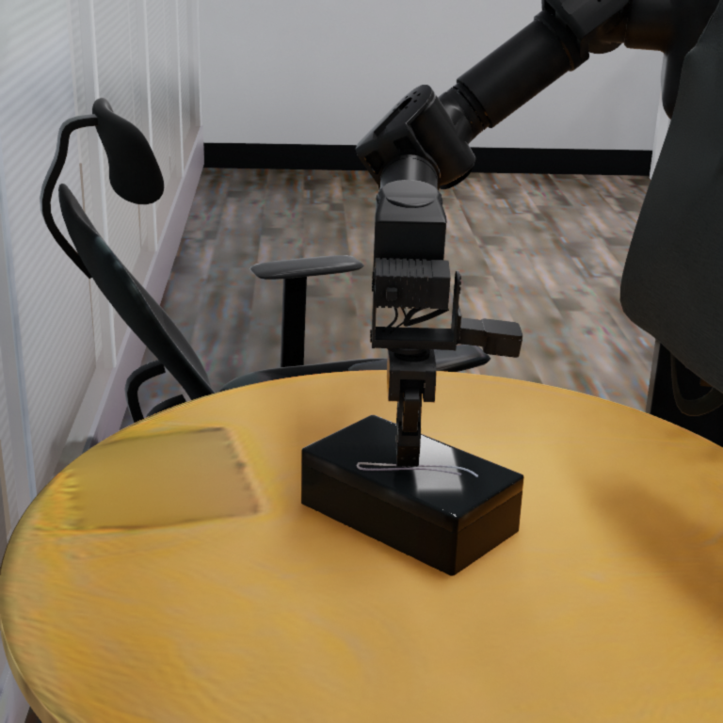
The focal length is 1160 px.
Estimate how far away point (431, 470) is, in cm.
141.1
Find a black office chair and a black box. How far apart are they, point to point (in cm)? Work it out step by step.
Black office chair: pixel (143, 184), depth ≈ 183.8 cm
Black box: pixel (446, 518), depth ≈ 132.0 cm
Difference in the image plane ≈ 63.7 cm
Depth difference = 183.8 − 132.0 = 51.8 cm
Total distance = √(difference in the image plane² + depth difference²) = √(63.7² + 51.8²) = 82.1 cm
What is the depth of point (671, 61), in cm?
158.1
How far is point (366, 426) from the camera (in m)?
1.515
